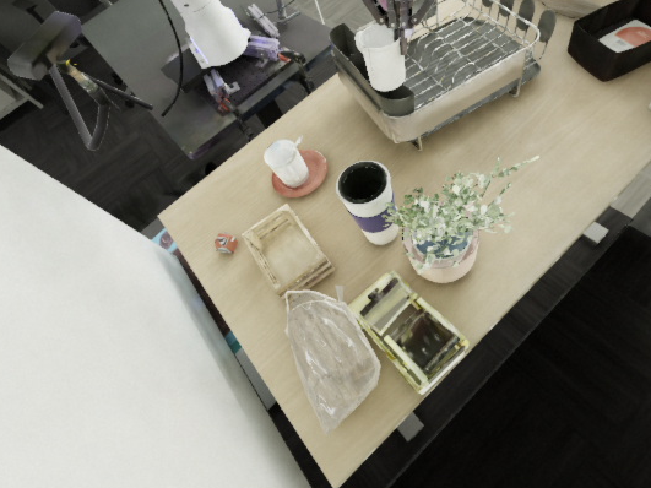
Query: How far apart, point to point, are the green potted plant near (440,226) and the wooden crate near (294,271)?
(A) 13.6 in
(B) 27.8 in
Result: (A) 13.6 in
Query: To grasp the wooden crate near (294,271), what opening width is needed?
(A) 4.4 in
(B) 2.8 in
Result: (A) 4.4 in
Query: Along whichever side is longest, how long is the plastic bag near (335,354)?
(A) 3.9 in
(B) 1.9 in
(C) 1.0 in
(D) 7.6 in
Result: (D) 7.6 in
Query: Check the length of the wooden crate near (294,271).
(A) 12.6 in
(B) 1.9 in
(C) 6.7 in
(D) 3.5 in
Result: (C) 6.7 in
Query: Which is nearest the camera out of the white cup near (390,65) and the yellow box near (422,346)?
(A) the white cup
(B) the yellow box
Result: (B) the yellow box
